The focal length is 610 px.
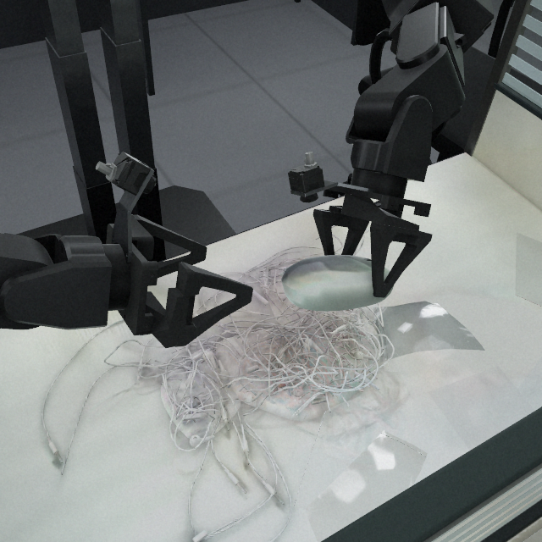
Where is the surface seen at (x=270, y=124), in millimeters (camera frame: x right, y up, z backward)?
(-2, 578, -2397)

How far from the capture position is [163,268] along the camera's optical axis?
0.60 m

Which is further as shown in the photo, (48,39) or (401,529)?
(48,39)

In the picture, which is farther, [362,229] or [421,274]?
[421,274]

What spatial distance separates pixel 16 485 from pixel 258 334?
0.31 m

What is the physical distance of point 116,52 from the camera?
3.324 ft

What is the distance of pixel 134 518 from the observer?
0.60m

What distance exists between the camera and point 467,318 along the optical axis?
800 mm

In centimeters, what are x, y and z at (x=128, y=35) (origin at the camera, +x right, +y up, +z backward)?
(-23.5, 38.9, -100.6)

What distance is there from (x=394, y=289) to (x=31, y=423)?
48.0 cm

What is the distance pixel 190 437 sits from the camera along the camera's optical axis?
2.172 ft

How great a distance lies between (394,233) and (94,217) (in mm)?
793

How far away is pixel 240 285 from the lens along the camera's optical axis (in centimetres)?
51.9

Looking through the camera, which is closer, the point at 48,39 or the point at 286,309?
the point at 286,309

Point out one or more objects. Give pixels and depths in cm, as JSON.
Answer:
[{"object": "transparent plastic sheet", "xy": [429, 318], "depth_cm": 75.1}, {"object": "computer mouse", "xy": [312, 290], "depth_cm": 58.8}]

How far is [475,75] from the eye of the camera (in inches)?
69.83

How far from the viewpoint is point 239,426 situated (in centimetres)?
67.6

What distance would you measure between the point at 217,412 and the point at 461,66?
0.47 m
